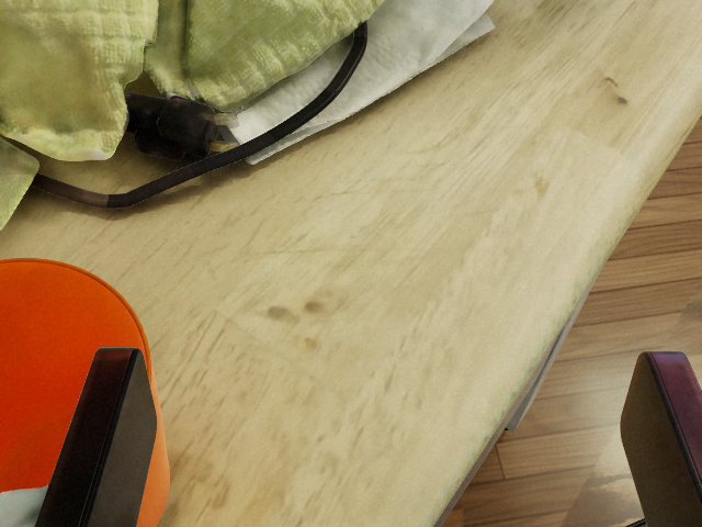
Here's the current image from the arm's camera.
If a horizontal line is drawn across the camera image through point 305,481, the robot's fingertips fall above it.
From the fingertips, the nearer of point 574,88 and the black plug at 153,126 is the black plug.
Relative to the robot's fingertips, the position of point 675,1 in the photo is higher.
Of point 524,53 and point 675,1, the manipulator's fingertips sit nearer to point 524,53.
